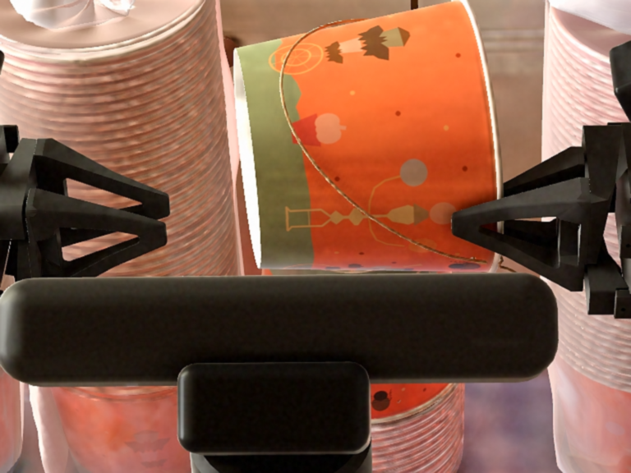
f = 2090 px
camera-to-paper bucket at (412,146) distance - 1147 millimetres
the spot at (227,472) camera range - 668 millimetres
the spot at (251,102) range from camera - 1157 millimetres
the spot at (34,169) depth value - 1169 millimetres
distance camera to the spot at (21,201) - 1134 millimetres
camera range to the spot at (58,252) - 1158 millimetres
the spot at (476,72) z distance from camera - 1152 millimetres
the spot at (541,191) z distance from camera - 1139 millimetres
